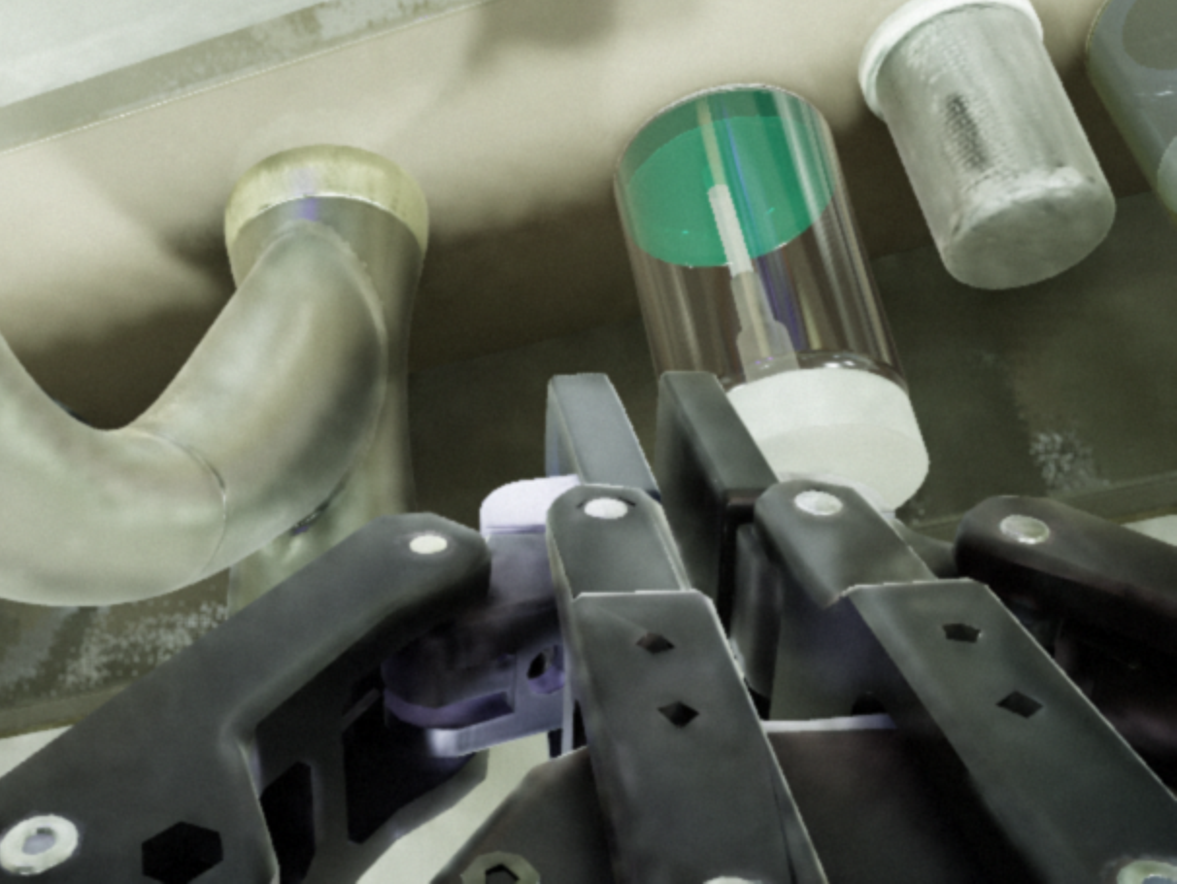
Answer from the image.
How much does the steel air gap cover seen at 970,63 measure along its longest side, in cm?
It's 7 centimeters long.
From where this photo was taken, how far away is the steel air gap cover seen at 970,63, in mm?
That's 317 millimeters.
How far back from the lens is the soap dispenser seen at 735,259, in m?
I'd say 0.32 meters.
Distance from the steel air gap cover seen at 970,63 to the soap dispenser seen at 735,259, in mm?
Estimated: 76 millimeters.
